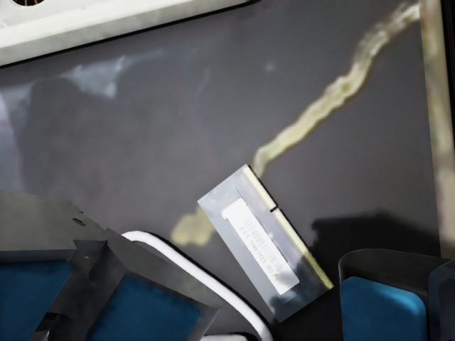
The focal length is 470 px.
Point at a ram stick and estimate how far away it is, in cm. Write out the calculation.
Pixel: (267, 270)
Endpoints: (223, 181), (307, 304)
Size in pixels = sqrt((307 - 223)^2 + (304 - 181)^2) = 149 px
Actual size ≈ 6.7 cm
Depth = focal length * actual size / size in pixels = 470 * 6.7 / 149 = 21.1 cm
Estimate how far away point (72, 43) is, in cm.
24.5
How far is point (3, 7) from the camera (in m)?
0.24
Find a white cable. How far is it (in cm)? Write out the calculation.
Pixel: (216, 288)
Endpoints: (133, 230), (271, 334)
Size in pixels = sqrt((271 - 133)^2 + (334 - 230)^2) = 173 px
Actual size ≈ 8.1 cm
Depth = focal length * actual size / size in pixels = 470 * 8.1 / 173 = 22.0 cm
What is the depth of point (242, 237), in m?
0.22
